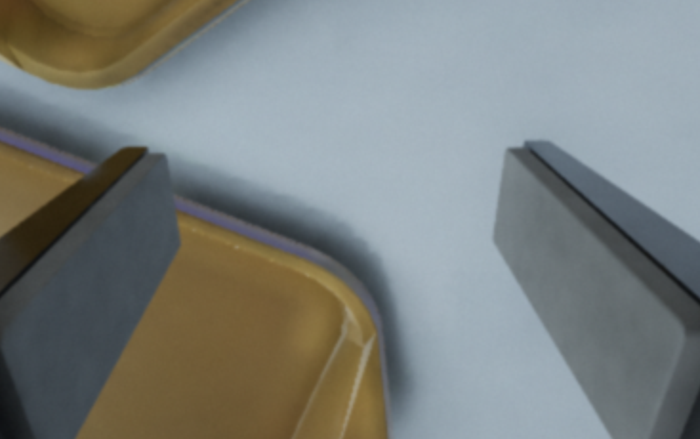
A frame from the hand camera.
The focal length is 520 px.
(1) Would the spot at pixel (8, 168) be farther from the viewpoint than the spot at pixel (531, 167)?
Solution: yes
(2) The spot at pixel (79, 56) — depth? (Unit: inches) Round it. Digits only.
Solution: 6
(3) In this photo, does the spot at pixel (111, 310) lie less than 1.1 in from the point the shot was taken from?
Solution: no
(4) How far into the scene is the spot at pixel (130, 369), counting from the camera? (Unit: inches) Round it. Digits only.
Solution: 9
(5) What depth would a depth sensor at the camera report for the spot at pixel (126, 432)? (Unit: inches) Round it. Digits only.
Solution: 10
(6) Less than 3.8 in between the lens and the spot at pixel (554, 292)?
Solution: yes
(7) If you measured straight from the spot at pixel (126, 432) to the spot at pixel (8, 168) with a ruler, what would you get? (Unit: inches) Round it. Digits only.
Solution: 6
